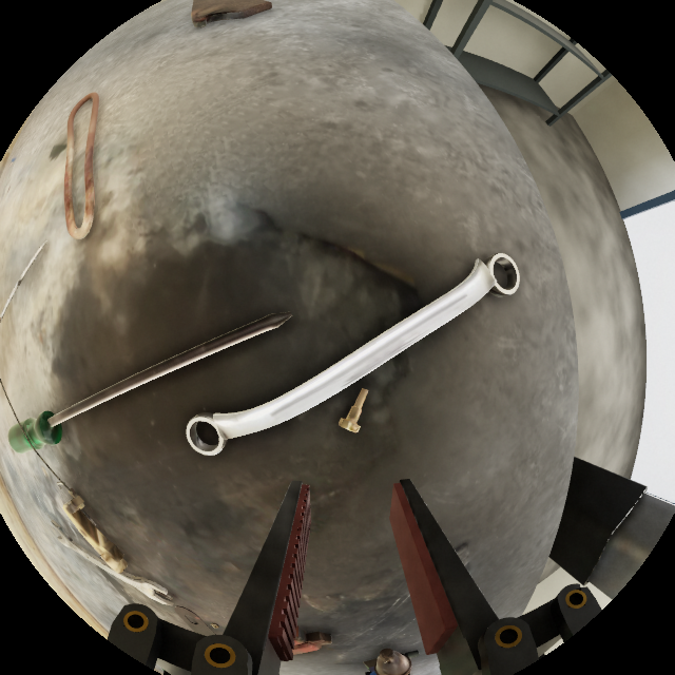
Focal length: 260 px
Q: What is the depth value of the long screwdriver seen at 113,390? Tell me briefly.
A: 0.122 metres, roughly.
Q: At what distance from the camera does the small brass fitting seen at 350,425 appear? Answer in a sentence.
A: I'd say 0.137 metres.
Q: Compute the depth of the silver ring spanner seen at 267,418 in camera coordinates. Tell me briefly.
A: About 0.130 metres from the camera.
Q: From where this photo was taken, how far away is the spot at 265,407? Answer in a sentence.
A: Its depth is about 0.131 metres.
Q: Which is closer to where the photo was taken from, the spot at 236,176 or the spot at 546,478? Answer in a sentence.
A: I'd say the spot at 236,176.
